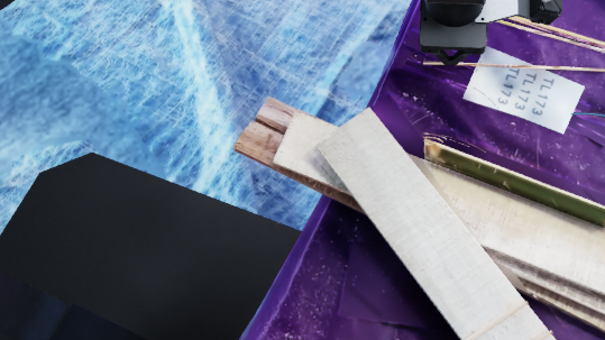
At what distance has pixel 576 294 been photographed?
698 millimetres

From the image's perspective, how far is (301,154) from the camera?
0.775 meters

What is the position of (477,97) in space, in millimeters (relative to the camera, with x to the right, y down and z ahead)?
(198, -82, 803)

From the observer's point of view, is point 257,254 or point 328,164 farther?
point 257,254

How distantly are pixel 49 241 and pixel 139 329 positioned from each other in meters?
0.208

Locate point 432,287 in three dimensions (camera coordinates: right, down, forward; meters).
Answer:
(0.127, 0.114, 0.705)

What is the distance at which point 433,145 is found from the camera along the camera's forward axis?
75.0cm

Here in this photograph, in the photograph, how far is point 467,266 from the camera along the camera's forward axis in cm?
70.5

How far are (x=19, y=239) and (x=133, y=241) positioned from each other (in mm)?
179

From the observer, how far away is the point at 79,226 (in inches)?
46.93

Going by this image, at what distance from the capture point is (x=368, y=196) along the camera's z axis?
0.739 meters

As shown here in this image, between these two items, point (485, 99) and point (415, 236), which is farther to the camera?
point (485, 99)

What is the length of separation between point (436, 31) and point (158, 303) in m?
0.639

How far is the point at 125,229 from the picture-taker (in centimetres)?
117.9

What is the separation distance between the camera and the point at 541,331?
0.679m

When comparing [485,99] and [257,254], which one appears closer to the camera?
[485,99]

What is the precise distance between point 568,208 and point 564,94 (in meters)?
0.147
